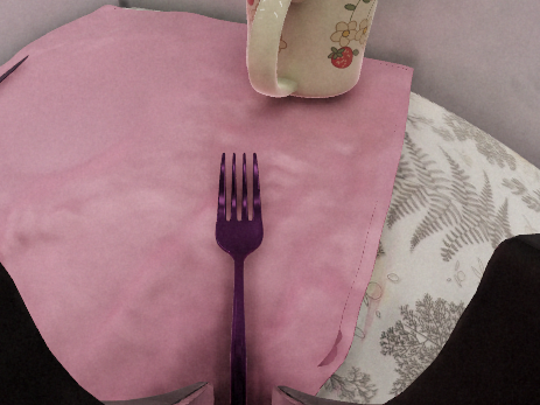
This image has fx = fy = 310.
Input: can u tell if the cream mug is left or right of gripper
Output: right
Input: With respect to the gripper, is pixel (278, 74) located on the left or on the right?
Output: right
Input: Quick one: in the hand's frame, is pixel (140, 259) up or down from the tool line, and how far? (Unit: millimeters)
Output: up by 27
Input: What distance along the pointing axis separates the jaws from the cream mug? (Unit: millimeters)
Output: 107
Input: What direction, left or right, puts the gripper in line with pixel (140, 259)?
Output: left
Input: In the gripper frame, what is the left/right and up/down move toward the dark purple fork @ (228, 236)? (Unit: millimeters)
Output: left by 7 and up by 37
